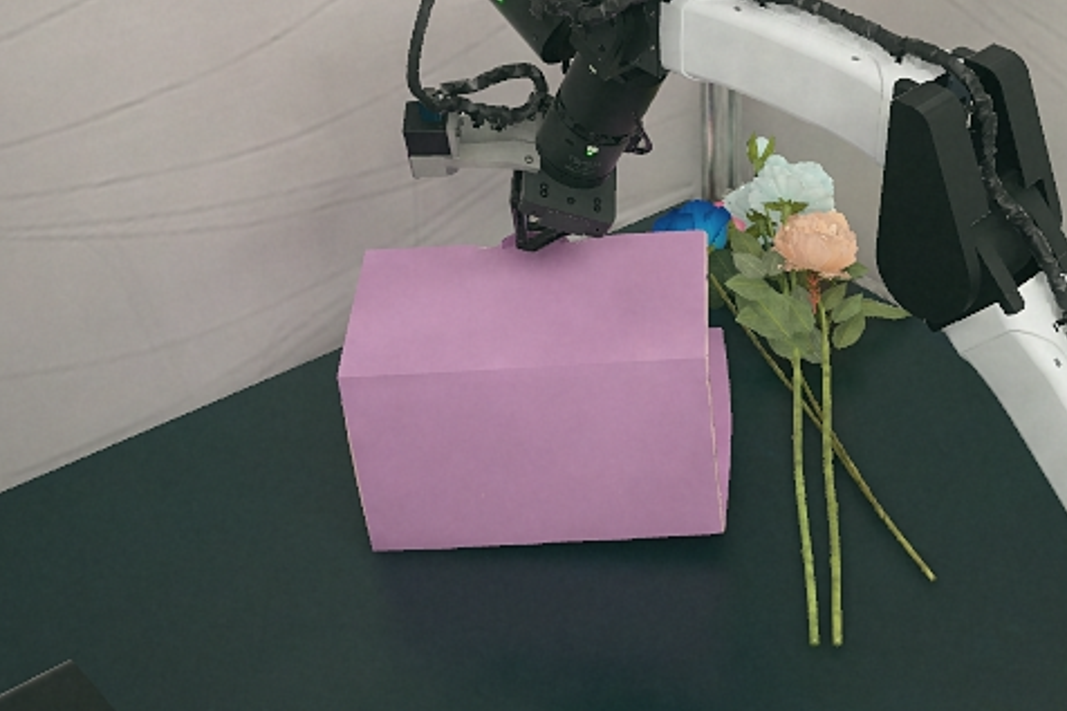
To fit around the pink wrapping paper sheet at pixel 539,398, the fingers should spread 0.21 m.
